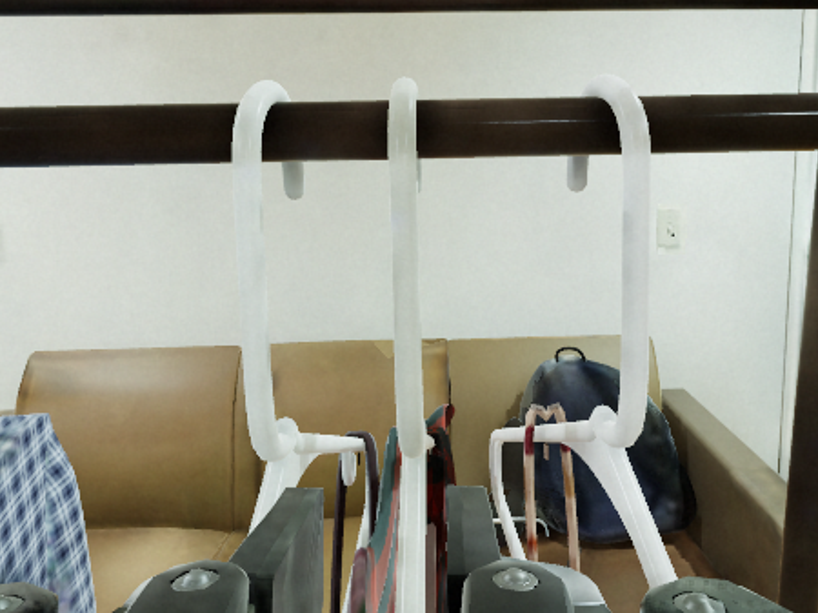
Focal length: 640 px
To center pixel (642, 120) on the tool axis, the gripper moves 6 cm right and 9 cm up.
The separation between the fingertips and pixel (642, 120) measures 11 cm.
